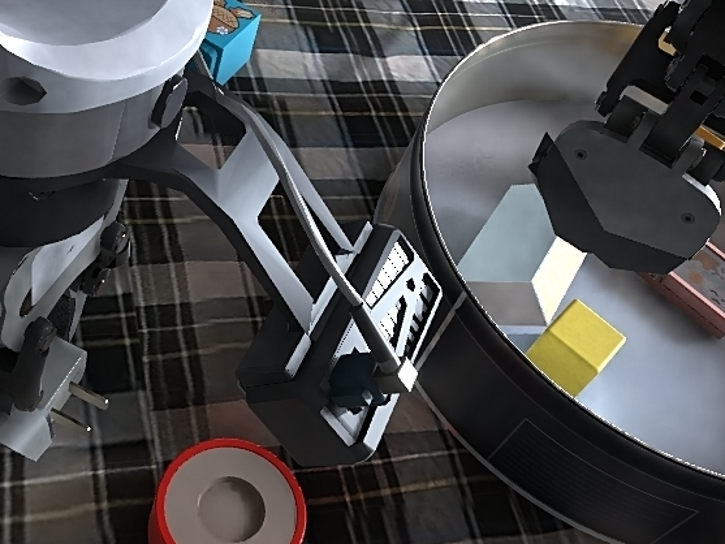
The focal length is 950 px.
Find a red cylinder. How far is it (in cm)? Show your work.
Location: (210, 525)
Edge pixels: (152, 508), (305, 508)
Apparent span = 305 - 152 = 153 px
True span ≈ 5.3 cm
Distance = focal length × true span / apparent span = 950 × 5.3 / 153 = 32.9 cm
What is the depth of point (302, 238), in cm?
43.6
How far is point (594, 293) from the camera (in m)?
0.451
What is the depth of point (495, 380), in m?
0.356
